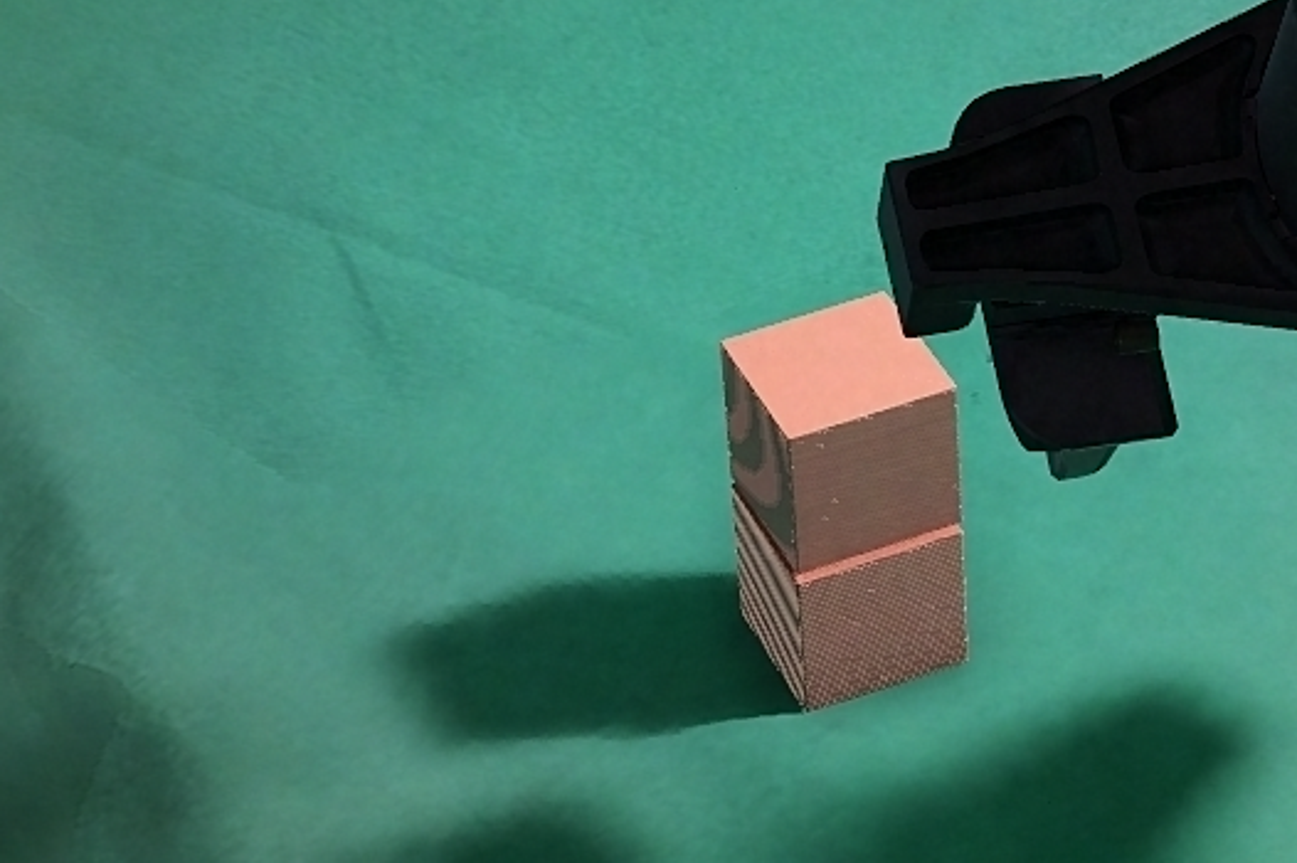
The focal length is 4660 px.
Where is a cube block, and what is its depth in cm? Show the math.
Position in the image: (827, 454)
Edge pixels: (808, 315), (880, 549)
Size in the image = sqrt((880 - 808)^2 + (549 - 315)^2) = 245 px
Real size: about 4.1 cm
Depth = focal length * real size / size in the image = 4660 * 4.1 / 245 = 78.0 cm
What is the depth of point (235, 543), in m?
0.843
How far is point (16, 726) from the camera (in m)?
0.807
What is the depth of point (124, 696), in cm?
80.8
